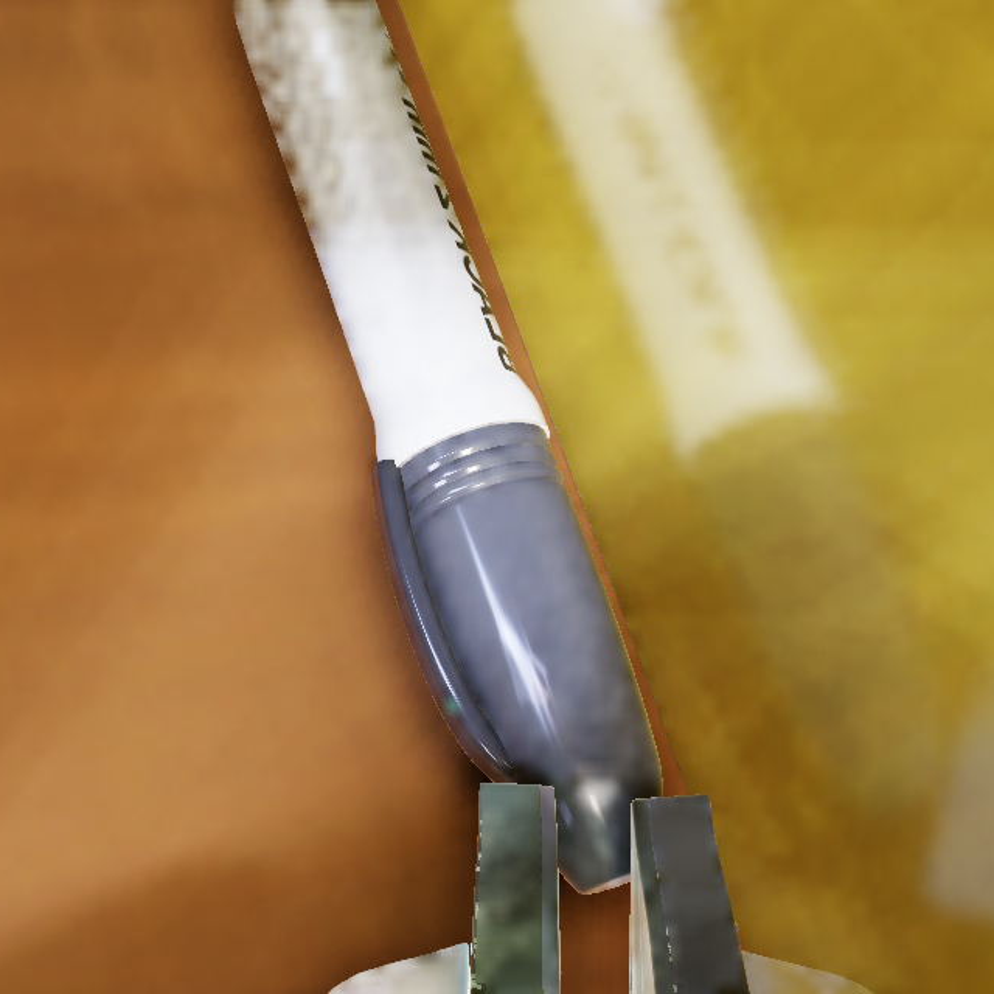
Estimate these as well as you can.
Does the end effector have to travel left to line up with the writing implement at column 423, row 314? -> yep
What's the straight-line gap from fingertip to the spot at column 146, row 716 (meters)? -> 0.046m
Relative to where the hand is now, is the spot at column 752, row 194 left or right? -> right
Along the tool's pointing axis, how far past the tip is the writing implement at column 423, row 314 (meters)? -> 0.035m
